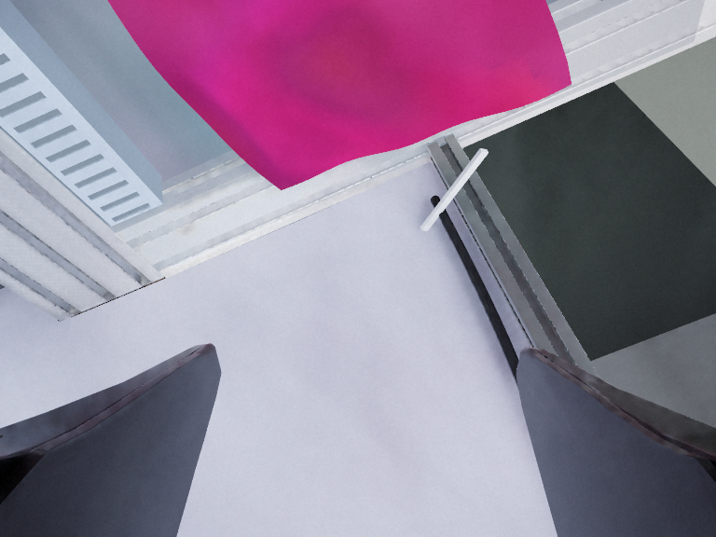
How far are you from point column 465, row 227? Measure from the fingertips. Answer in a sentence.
The gap is 21.9 cm.
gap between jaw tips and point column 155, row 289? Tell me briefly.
About 30.1 cm from point column 155, row 289.
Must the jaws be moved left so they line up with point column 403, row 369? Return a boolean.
False
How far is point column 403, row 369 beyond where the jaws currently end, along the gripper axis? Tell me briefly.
8.2 cm or so.
